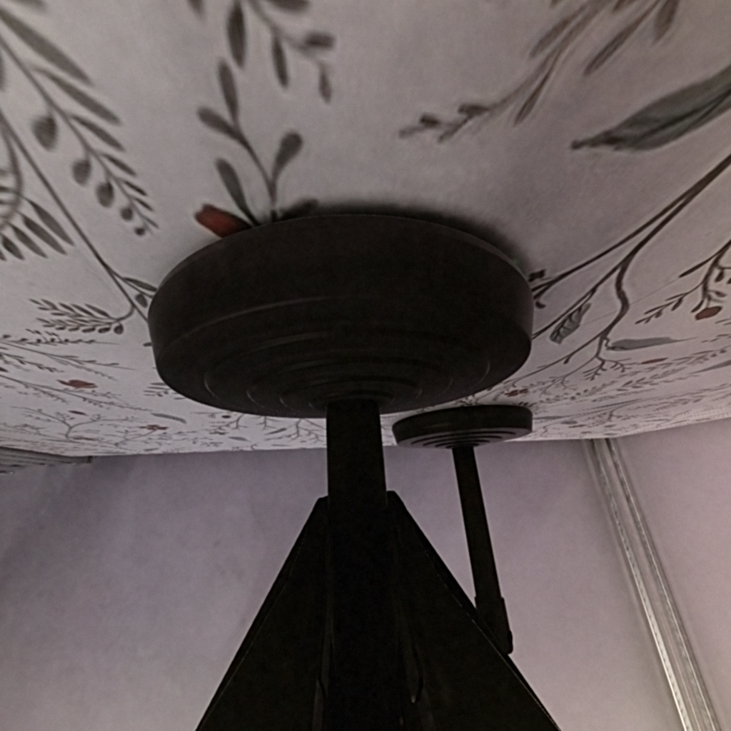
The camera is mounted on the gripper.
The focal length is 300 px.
lens-to-black round-base phone stand near [262, 332] distance: 2.3 inches
camera depth of the spot at [167, 707]: 12.3 inches
lens-to-spot at [162, 63] distance: 1.4 inches
the spot at [41, 41] observed depth: 1.4 inches
depth margin the spot at [727, 437] over the spot at [440, 447]: 3.7 inches
depth to the spot at [686, 727]: 14.5 inches
the spot at [151, 650] depth from viewpoint: 12.9 inches
